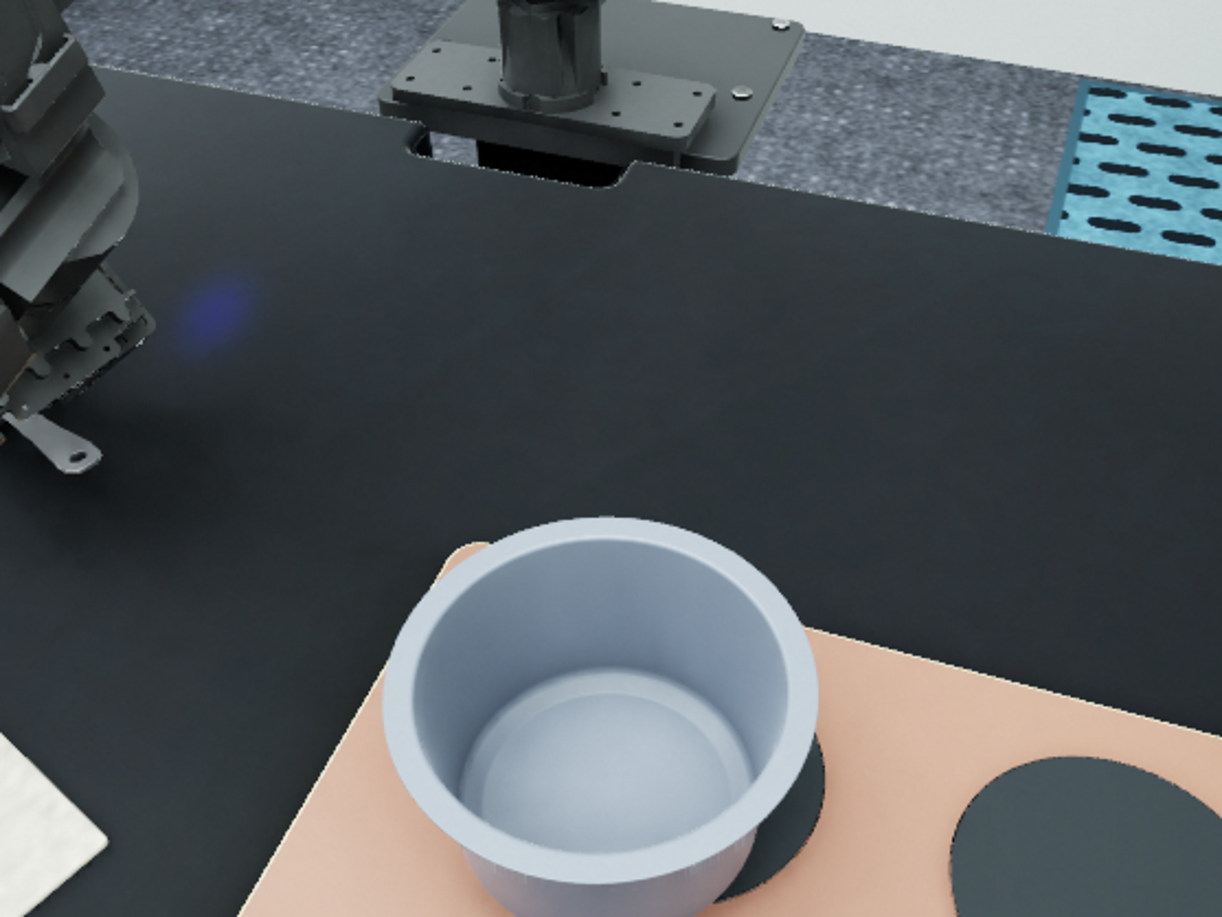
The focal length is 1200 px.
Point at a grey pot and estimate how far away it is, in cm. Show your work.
Location: (626, 786)
Edges: (480, 550), (738, 872)
Size in the image = √((738 - 480)² + (872 - 550)²) = 413 px
True size ≈ 13.0 cm
Distance = focal length × true size / size in the image = 1200 × 13.0 / 413 = 37.8 cm
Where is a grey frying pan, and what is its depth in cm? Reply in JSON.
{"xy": [42, 428], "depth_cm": 50.6}
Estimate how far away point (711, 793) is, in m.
0.41
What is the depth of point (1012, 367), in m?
0.59
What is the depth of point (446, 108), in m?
0.76
